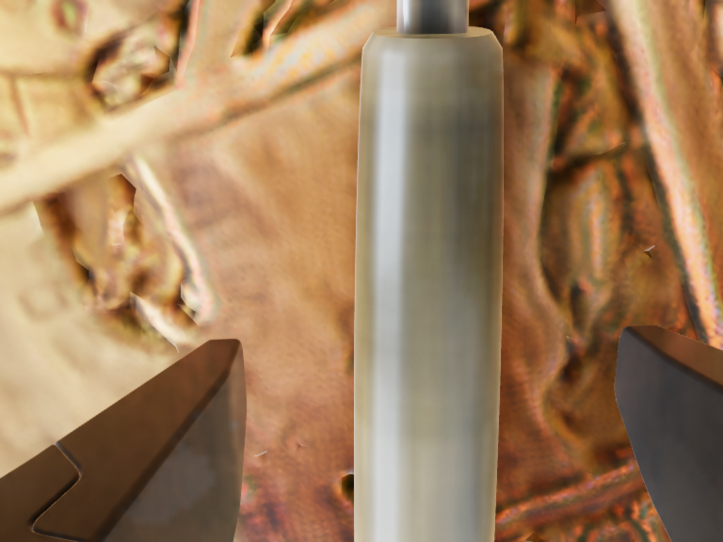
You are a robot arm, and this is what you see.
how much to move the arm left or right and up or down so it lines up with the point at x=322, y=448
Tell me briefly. 14 millimetres left and 24 millimetres down to line up with the point at x=322, y=448.
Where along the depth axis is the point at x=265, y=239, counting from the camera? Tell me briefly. Approximately 122 millimetres.
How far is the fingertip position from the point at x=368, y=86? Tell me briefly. About 37 millimetres from the point at x=368, y=86.
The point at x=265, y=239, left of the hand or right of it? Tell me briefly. The point at x=265, y=239? left.
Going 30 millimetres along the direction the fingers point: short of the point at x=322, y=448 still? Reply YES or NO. NO.
